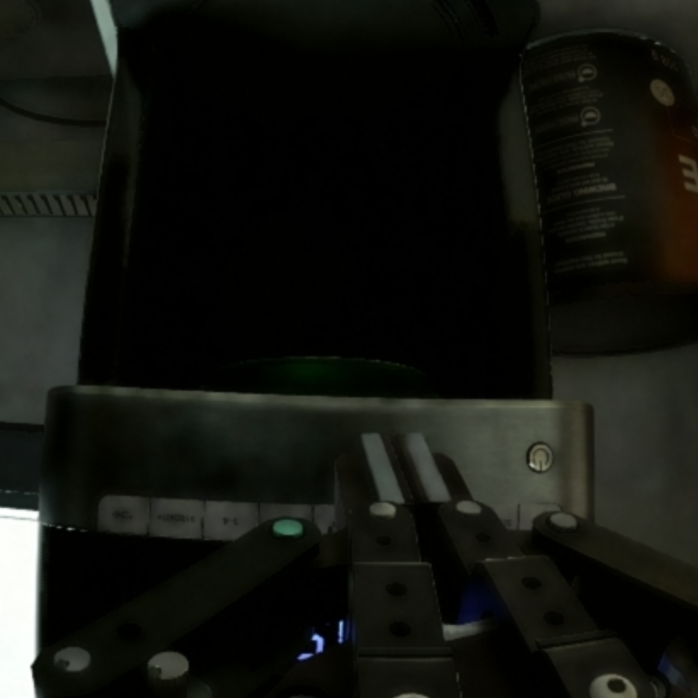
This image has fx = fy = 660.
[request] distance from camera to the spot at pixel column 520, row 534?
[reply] 4.9 in
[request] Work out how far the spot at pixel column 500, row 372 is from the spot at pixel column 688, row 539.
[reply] 13.3 in
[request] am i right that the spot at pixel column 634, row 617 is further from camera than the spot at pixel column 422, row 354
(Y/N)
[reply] N
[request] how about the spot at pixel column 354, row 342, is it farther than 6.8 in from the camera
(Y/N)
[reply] Y
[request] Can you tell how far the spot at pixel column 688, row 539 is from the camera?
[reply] 19.8 in
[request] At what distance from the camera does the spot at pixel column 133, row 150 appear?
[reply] 10.8 in
